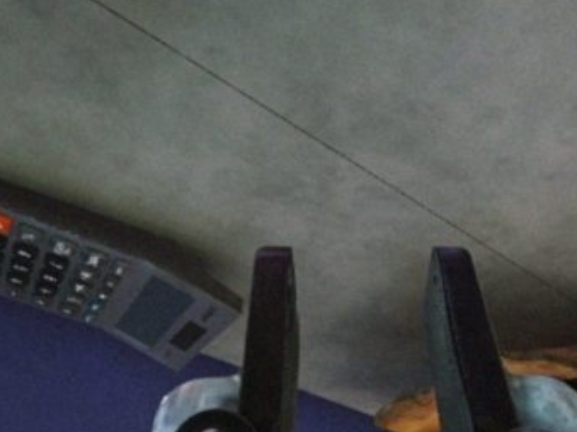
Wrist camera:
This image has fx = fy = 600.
Seen from the camera, the gray calculator at <116, 272> lies at a depth of 281 mm.
From the viewpoint of this photo, the spot at pixel <467, 264> is 106 mm away.
As for the spot at pixel <557, 225> and the spot at pixel <472, 369>, the farther away is the spot at pixel <557, 225>.
The distance between the camera and the spot at pixel <167, 308> comes out to 299 mm.
Along the camera's viewing axis, the spot at pixel <285, 43> is 179 mm out.
The spot at pixel <308, 133> lies at roughly 211 mm from the camera.
The spot at pixel <310, 422> appears at a camera distance of 472 mm.
Measured point to point, the spot at pixel <310, 422> and the gray calculator at <116, 272> are 253 mm apart.
